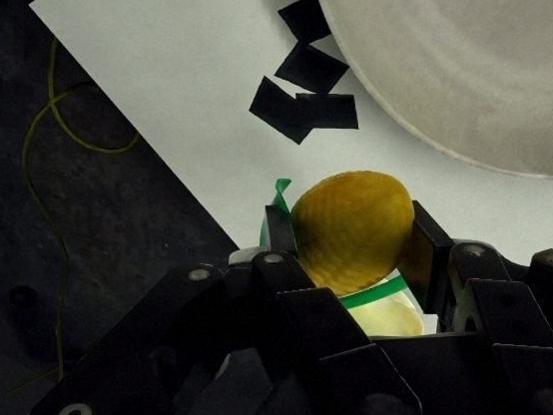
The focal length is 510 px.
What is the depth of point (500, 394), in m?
0.082
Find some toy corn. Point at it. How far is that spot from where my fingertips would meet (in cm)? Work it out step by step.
Where the fingertips would meet: at (338, 227), depth ≈ 17.4 cm
Toy corn: at (357, 239), depth ≈ 14.9 cm
Forward = object depth − fingertip depth = 14.9 − 17.4 = -2.5 cm
Right of the fingertips ≈ 0.2 cm
Down from the fingertips ≈ 0.4 cm
Straight-line distance = √(forward² + right² + down²) = √((-2.5)² + 0.2² + 0.4²) = 2.5 cm
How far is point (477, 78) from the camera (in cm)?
21.3
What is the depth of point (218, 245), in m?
1.386
